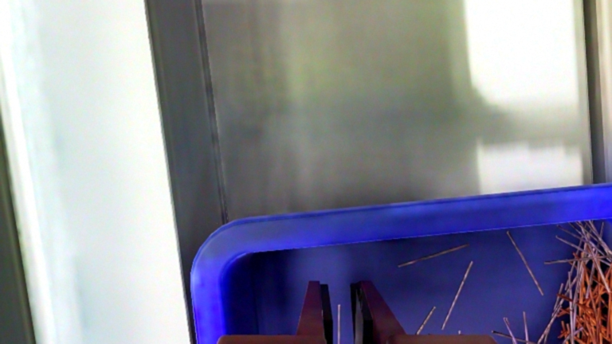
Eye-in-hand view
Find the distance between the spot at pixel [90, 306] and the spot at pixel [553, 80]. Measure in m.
Measured point to point, the spot at pixel [90, 306] and the spot at pixel [553, 80] are 0.354 m apart.
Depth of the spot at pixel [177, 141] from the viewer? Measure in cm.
Measured from the camera, the spot at pixel [177, 141] is 19.1 cm away.
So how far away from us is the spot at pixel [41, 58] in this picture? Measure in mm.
The depth of the spot at pixel [41, 58] is 369 mm.
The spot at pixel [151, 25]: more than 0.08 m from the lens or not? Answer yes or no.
Yes
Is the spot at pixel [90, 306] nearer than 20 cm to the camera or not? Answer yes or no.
No
